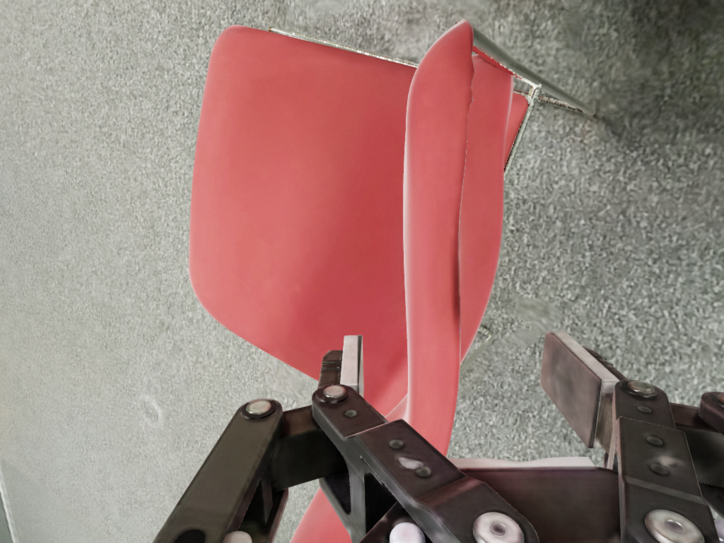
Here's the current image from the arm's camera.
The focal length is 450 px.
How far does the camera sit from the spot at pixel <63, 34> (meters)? 1.439
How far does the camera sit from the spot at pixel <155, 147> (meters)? 1.358
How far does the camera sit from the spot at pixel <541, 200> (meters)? 0.860
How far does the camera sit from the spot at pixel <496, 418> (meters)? 1.022
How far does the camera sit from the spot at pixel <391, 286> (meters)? 0.577
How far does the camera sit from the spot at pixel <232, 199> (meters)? 0.641
